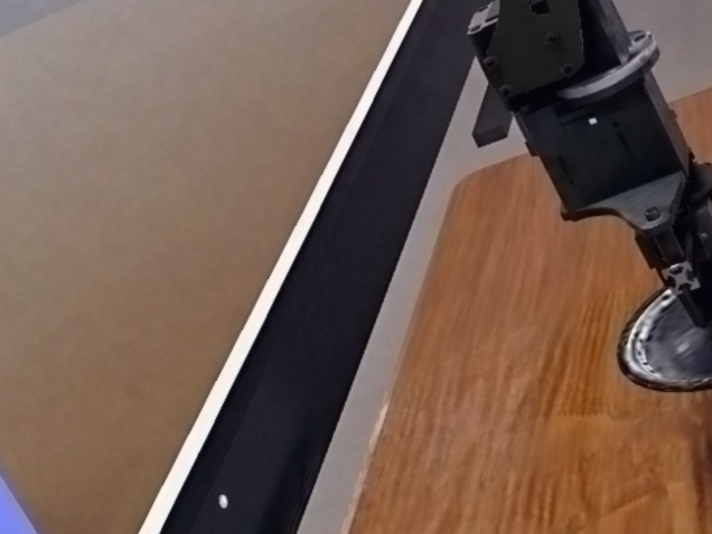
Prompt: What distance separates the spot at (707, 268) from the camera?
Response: 55.2 centimetres.

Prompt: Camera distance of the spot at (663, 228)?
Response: 51.5 centimetres.

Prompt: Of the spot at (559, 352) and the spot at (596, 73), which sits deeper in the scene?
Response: The spot at (559, 352).

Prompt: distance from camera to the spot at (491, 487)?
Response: 69.7 centimetres.

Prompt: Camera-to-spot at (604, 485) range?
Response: 65.8 centimetres.

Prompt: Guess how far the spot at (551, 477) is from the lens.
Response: 68.1 centimetres.

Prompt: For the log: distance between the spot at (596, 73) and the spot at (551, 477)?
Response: 21.7 centimetres.

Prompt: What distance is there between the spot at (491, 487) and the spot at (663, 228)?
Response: 21.6 centimetres.

